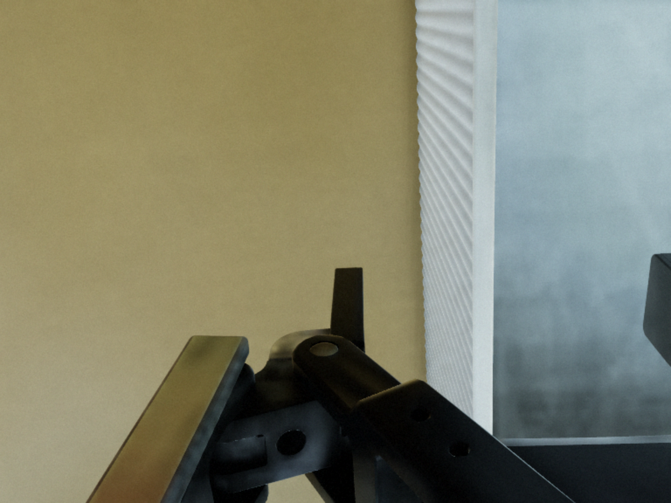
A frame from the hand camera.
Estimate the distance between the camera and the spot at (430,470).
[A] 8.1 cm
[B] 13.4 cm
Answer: A
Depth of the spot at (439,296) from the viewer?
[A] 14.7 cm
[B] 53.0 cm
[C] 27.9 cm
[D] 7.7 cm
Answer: C
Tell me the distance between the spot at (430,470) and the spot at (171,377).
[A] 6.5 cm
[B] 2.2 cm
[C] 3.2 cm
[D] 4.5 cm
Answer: D
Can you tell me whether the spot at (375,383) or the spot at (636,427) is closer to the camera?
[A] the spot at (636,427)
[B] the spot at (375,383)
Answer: B
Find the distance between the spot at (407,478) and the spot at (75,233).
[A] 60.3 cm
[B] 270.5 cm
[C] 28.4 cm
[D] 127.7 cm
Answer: C
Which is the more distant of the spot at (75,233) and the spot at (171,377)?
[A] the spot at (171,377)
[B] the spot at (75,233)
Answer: B
